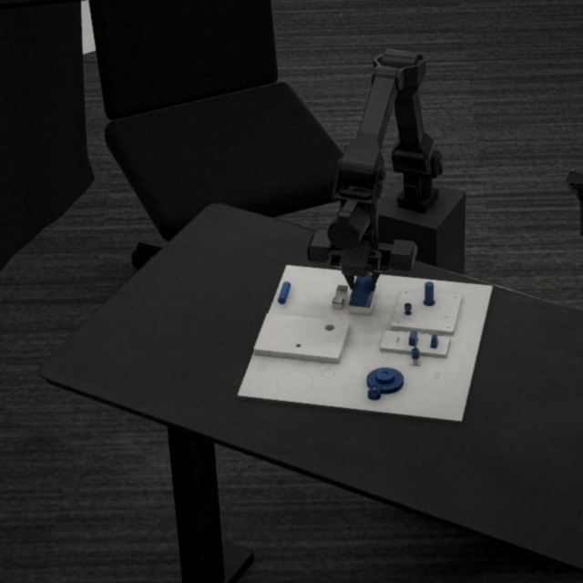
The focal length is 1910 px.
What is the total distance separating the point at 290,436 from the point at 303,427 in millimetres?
32

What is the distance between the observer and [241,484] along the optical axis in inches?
164.29

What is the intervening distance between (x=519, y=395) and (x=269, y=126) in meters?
1.44

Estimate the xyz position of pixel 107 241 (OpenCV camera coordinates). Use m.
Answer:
(-0.475, -0.128, 4.936)

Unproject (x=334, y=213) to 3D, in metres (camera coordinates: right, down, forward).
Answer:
(0.113, -0.204, 5.003)

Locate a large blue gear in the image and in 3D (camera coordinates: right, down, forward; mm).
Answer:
(392, 378), at (170, 147, 3232)

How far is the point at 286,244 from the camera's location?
11.822 feet

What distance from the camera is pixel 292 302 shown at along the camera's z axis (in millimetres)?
3445

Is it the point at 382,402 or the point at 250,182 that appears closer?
the point at 382,402

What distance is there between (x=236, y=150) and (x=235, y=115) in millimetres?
158

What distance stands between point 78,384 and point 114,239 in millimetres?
1686

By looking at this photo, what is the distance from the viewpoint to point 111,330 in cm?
340.9

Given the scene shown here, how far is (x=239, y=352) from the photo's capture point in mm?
3343

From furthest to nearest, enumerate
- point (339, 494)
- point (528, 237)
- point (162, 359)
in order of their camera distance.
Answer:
point (528, 237), point (339, 494), point (162, 359)

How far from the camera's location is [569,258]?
15.769ft

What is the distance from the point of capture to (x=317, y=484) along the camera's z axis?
416.4cm

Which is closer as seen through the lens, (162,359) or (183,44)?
(162,359)

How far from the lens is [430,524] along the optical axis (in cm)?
405.1
